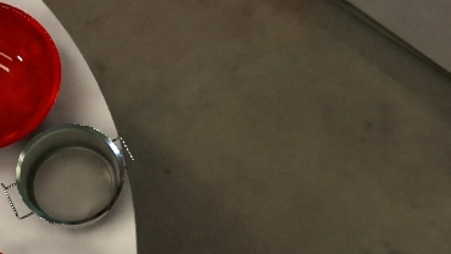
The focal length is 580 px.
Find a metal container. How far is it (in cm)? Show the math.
Location: (93, 176)
Edge pixels: (15, 165), (123, 186)
Span in pixels = √((123 − 15)² + (186 − 165)²) = 110 px
Actual span ≈ 10.1 cm
Distance from the camera = focal length × actual span / span in pixels = 580 × 10.1 / 110 = 53.3 cm
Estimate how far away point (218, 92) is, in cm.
146.8
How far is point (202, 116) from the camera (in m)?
1.440
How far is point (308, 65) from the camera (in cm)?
152.6
